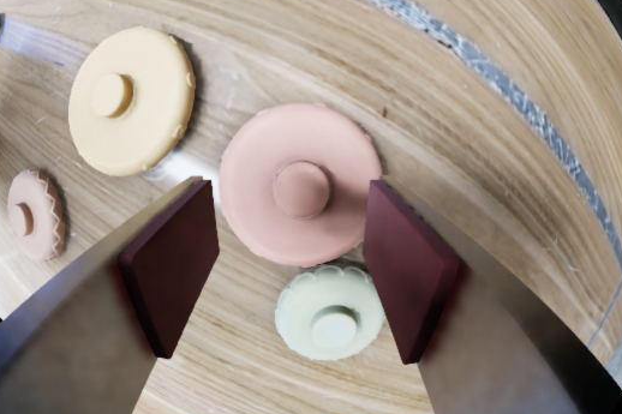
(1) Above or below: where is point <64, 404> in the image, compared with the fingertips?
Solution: Below.
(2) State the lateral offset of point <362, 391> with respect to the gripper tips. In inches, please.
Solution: Right by 2.3 inches.
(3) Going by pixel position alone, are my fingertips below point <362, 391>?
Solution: No.
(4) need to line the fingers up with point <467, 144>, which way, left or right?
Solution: Right.
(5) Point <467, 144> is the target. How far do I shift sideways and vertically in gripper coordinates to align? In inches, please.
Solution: Right by 4.3 inches, up by 0.6 inches.
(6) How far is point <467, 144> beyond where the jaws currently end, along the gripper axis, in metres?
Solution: 0.078 metres.
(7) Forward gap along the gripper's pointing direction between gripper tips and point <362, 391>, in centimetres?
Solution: 4.1 centimetres.
